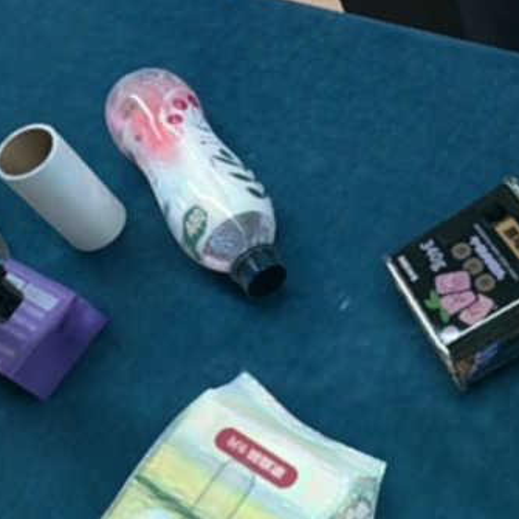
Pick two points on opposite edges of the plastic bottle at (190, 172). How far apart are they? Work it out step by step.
True size ≈ 5.8 cm
Endpoints: (156, 196), (228, 148)
Size in pixels = sqrt((228 - 156)^2 + (196 - 148)^2) = 87 px
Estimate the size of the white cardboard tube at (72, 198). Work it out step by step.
True size ≈ 10.4 cm
Endpoints: (10, 136), (112, 239)
Size in pixels = sqrt((112 - 10)^2 + (239 - 136)^2) = 145 px
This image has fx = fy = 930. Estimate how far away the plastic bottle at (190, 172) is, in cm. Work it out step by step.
Depth = focal length * true size / size in pixels = 930 * 5.8 / 87 = 62.0 cm
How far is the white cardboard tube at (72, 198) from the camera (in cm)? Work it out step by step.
Depth = focal length * true size / size in pixels = 930 * 10.4 / 145 = 66.7 cm
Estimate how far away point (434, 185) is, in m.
0.636
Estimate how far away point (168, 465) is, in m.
0.501
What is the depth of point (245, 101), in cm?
72.3
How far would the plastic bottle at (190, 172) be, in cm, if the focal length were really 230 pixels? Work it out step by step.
Depth = focal length * true size / size in pixels = 230 * 5.8 / 87 = 15.3 cm
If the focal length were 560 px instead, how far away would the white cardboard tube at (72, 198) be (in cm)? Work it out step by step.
Depth = focal length * true size / size in pixels = 560 * 10.4 / 145 = 40.2 cm
